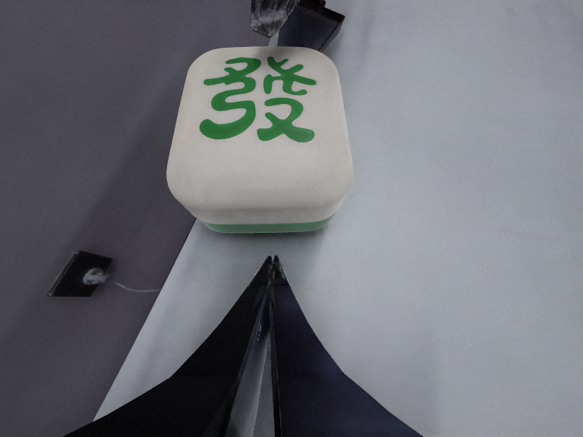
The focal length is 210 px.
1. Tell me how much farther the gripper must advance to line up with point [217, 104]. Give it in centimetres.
2.9 cm
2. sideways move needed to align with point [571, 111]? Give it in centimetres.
right by 25.1 cm
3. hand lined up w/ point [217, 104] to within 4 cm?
no
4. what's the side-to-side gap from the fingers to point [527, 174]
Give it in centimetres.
right by 18.6 cm
